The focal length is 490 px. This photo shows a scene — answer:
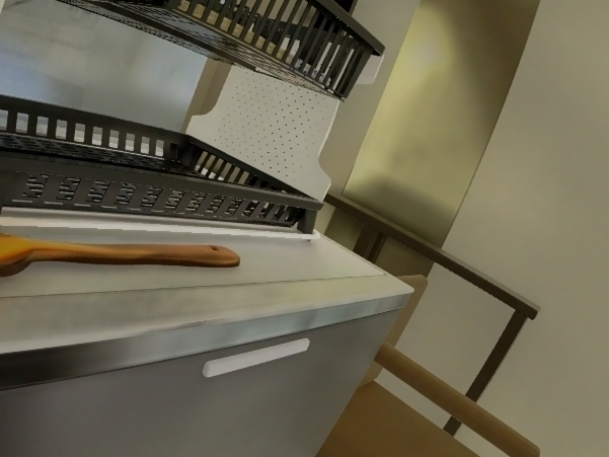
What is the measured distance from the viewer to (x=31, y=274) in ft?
0.851

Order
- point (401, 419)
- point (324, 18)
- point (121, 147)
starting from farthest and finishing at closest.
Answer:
point (401, 419) → point (121, 147) → point (324, 18)

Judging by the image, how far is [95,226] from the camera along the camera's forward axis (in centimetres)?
34.3

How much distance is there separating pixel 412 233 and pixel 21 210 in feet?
4.297

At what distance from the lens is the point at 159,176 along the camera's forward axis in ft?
1.305

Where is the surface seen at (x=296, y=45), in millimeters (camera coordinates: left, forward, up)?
(6, 679, 268)

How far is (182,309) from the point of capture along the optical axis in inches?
11.98

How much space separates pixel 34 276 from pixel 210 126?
0.532 meters

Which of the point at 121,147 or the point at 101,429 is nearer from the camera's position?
the point at 101,429

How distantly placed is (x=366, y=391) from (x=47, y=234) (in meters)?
0.867

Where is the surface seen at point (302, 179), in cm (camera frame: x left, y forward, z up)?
(0.2, 66.3, 6.6)

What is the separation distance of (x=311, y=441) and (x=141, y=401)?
42.0cm

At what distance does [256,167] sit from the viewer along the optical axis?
70.1 cm

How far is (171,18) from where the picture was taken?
0.397 metres

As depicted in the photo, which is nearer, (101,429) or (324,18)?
(101,429)

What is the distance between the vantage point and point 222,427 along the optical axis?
406mm

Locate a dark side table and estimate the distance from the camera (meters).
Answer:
(383, 227), 1.450 meters

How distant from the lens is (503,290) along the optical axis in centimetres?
125.1
